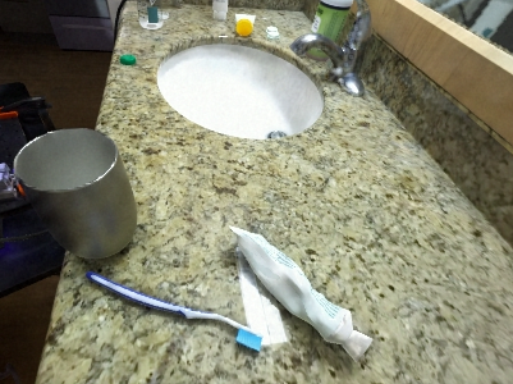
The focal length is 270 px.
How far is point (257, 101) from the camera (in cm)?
75.2
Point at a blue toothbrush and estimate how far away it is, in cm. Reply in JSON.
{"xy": [244, 334], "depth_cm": 24.1}
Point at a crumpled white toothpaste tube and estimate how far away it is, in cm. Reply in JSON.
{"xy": [282, 283], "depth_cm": 26.2}
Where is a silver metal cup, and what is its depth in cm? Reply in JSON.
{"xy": [81, 197], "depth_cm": 20.5}
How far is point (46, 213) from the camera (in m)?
0.21
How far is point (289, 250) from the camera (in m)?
0.31
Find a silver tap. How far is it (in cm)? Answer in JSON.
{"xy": [363, 26], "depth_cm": 50.5}
